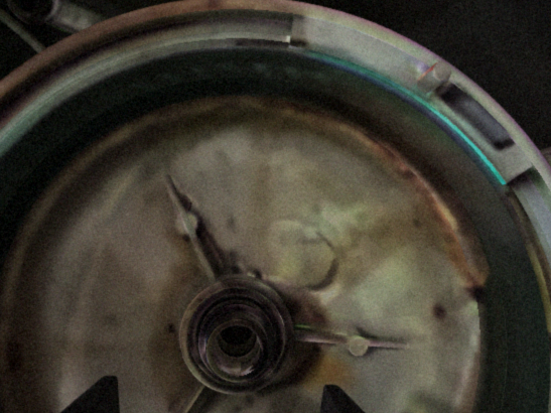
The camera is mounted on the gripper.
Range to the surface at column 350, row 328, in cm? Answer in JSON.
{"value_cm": 16.8}
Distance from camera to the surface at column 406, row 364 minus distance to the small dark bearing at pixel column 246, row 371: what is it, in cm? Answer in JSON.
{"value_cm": 3.0}
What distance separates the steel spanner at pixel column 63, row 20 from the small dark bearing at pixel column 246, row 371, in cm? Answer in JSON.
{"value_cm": 14.4}
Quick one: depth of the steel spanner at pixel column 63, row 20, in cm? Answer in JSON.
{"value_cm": 17.0}
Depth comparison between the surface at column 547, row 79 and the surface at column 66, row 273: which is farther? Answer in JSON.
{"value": "surface at column 547, row 79"}
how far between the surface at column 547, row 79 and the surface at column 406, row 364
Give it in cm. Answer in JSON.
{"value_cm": 12.4}
